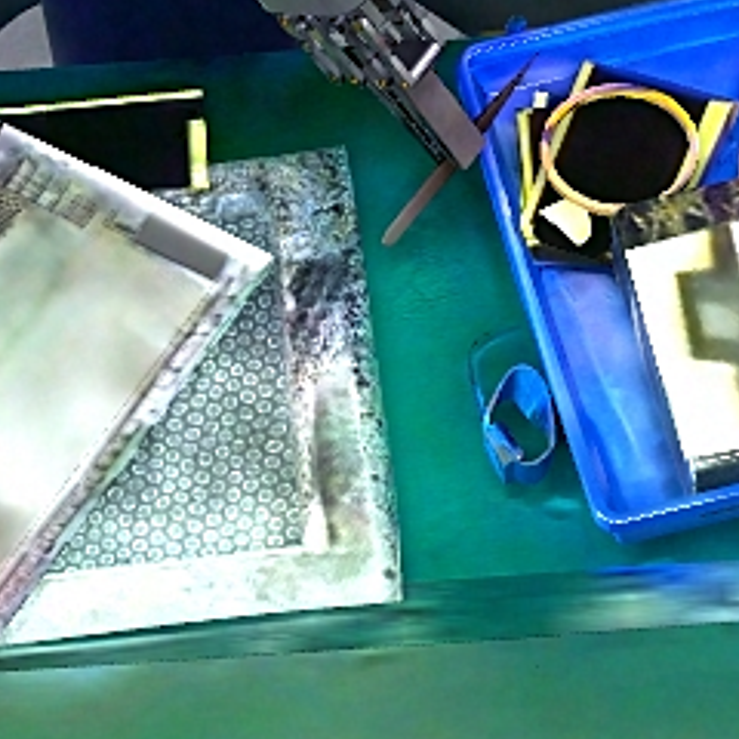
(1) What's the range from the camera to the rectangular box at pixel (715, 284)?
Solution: Maybe 2.23 m.
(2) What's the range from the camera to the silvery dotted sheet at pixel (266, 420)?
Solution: Maybe 2.28 m.
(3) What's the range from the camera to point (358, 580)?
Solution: Maybe 2.23 m.
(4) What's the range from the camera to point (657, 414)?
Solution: Maybe 2.25 m.
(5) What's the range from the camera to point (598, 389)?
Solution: Maybe 2.26 m.
